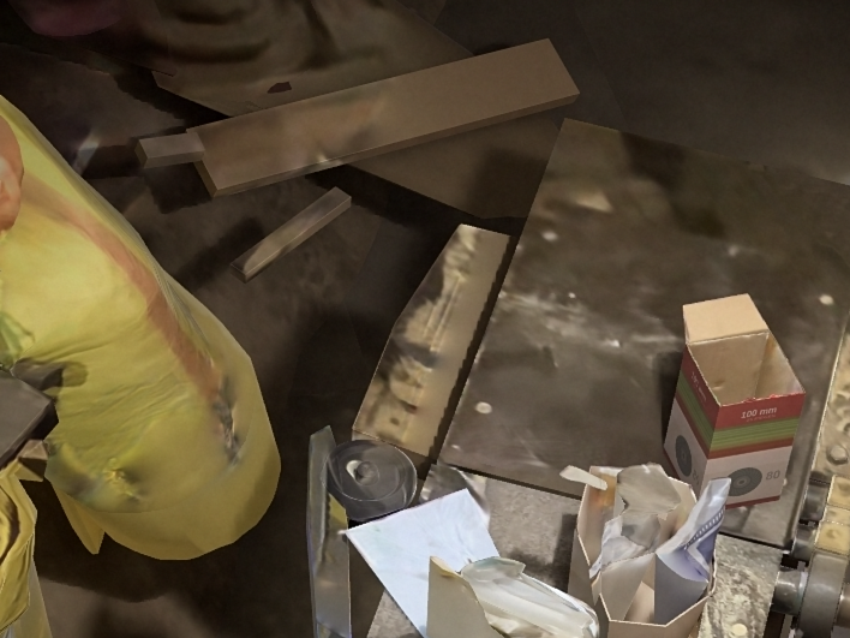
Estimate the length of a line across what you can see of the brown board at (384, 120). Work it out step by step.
Physical size: about 11.4 cm
Edge pixels: (374, 81), (392, 151)
Apparent size = sqrt((392 - 374)^2 + (151 - 81)^2) = 72 px
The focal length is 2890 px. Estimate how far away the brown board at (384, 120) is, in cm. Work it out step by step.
Distance = focal length * physical size / apparent size = 2890 * 11.4 / 72 = 457.6 cm
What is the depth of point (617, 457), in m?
3.388
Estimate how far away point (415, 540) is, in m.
3.251
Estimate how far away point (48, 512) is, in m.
3.992
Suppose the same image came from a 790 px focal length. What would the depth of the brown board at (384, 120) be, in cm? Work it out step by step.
Distance = focal length * physical size / apparent size = 790 * 11.4 / 72 = 125.1 cm
